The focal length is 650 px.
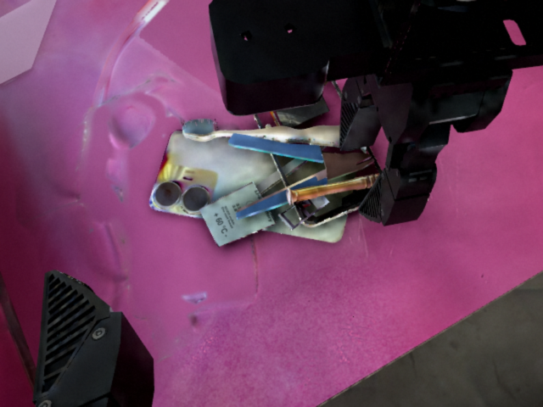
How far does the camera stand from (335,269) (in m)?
0.504

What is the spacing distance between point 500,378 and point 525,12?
963mm

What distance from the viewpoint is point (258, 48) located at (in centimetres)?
27.8

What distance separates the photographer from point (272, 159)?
21.28 inches

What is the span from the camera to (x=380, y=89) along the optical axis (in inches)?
14.18

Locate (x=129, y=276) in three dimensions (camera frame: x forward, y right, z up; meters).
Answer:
(0.528, -0.116, -0.060)

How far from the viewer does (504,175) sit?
0.507 m

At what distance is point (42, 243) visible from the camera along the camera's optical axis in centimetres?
55.0

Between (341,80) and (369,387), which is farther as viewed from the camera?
(369,387)

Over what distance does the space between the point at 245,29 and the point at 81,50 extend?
0.375 metres

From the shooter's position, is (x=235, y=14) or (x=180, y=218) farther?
(x=180, y=218)

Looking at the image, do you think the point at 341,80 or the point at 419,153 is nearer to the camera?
the point at 419,153

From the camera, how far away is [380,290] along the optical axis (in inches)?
19.41

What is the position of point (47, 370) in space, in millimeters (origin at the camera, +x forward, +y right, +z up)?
(203, -70, -53)

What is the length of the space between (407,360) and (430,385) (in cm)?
5.8

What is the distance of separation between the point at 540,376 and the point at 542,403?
0.149 meters

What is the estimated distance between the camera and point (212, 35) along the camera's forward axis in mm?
287
